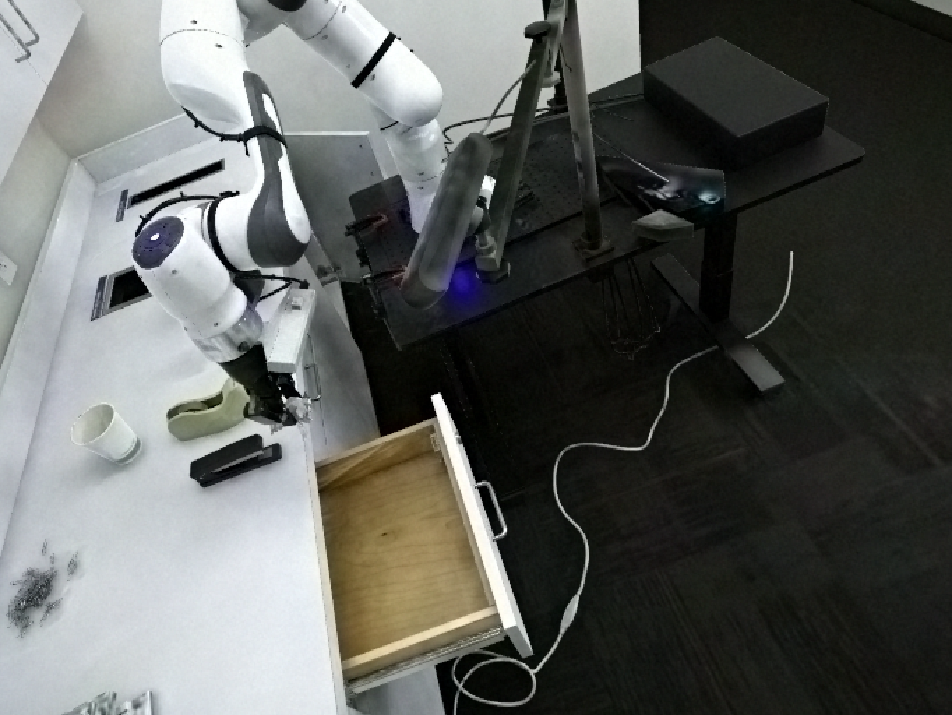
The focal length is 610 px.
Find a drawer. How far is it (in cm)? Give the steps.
Pixel: (412, 588)
Opposite edges: (389, 434), (437, 663)
Apparent span = √((437 - 389)² + (663 - 434)²) = 234 px
Physical span ≈ 38.1 cm
Distance from the camera = focal length × physical span / apparent span = 610 × 38.1 / 234 = 99.3 cm
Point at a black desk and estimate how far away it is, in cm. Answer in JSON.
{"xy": [554, 201], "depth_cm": 137.1}
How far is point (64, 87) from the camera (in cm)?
181.2
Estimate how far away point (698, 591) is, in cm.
151.4
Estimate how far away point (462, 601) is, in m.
0.982
